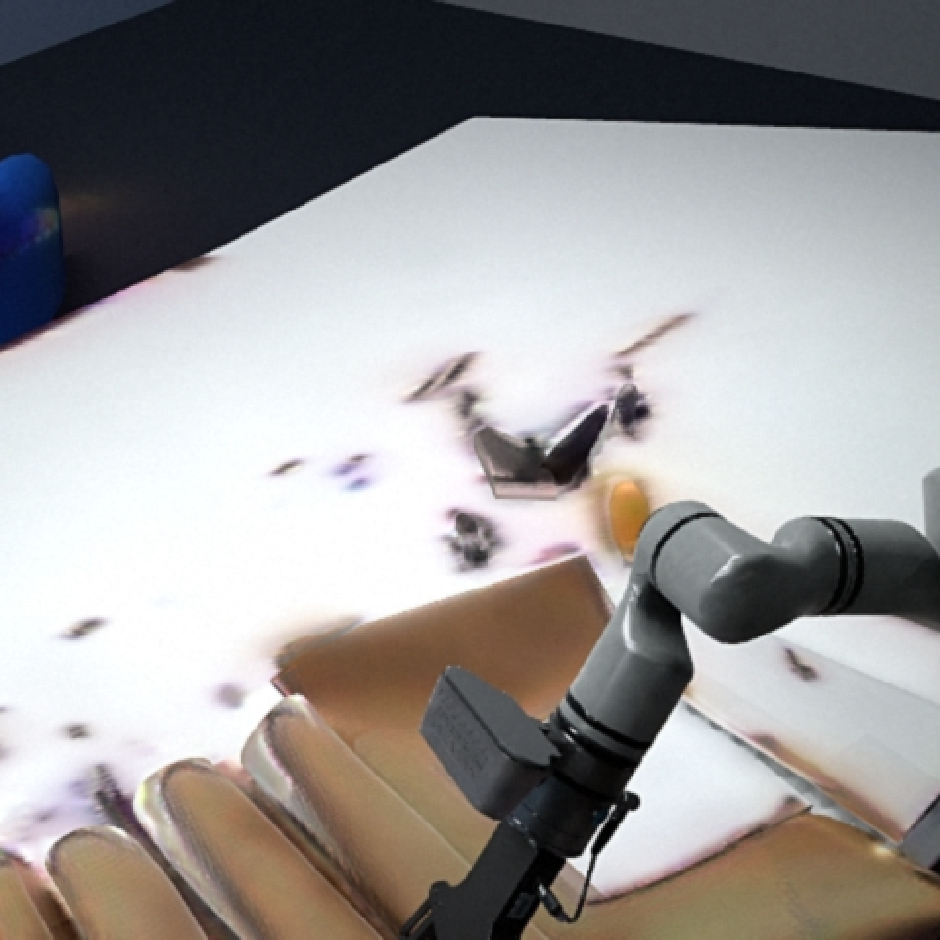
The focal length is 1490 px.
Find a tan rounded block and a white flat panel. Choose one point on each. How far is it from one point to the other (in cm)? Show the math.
Tan rounded block: at (353, 815), depth ≈ 117.4 cm
White flat panel: at (825, 702), depth ≈ 135.8 cm
Offset across the image ≈ 43.4 cm
Depth offset = 135.8 - 117.4 = 18.4 cm
Straight-line distance = √(offset across the image² + depth offset²) = √(43.4² + 18.4²) = 47.1 cm
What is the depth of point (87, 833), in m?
1.150
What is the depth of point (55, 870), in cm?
113.2
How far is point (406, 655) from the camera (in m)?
1.398
